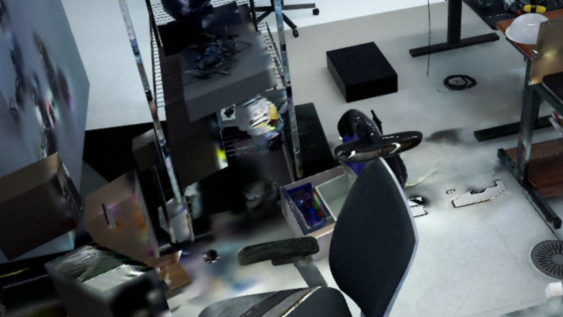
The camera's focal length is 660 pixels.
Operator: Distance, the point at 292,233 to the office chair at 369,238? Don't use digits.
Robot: One hundred thirty-three centimetres.
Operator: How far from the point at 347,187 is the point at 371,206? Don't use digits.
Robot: One hundred forty centimetres.
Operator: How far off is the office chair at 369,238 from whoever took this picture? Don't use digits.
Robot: One hundred eighty-six centimetres.
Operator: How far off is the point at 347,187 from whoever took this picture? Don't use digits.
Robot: Three hundred twenty-four centimetres.
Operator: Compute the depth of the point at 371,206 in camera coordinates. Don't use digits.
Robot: One hundred eighty-four centimetres.
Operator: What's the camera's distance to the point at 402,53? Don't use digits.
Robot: Four hundred forty-three centimetres.
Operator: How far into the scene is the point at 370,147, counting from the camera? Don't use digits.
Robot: Three hundred nine centimetres.
